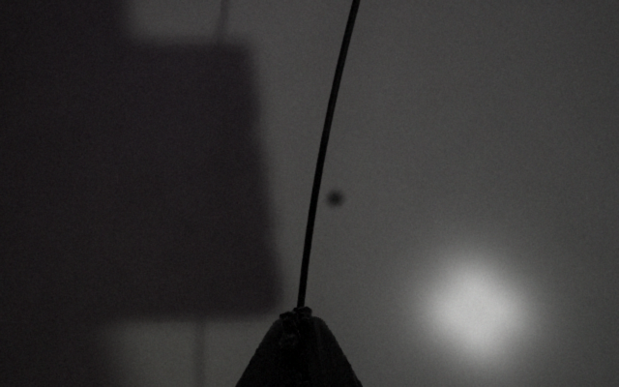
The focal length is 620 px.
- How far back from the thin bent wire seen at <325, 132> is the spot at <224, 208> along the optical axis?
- 67 millimetres
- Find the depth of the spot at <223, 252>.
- 167 millimetres
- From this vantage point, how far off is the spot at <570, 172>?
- 169 millimetres
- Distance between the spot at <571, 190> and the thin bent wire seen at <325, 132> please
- 99 millimetres
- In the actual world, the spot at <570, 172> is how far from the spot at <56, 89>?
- 139 millimetres
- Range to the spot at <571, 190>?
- 169 millimetres
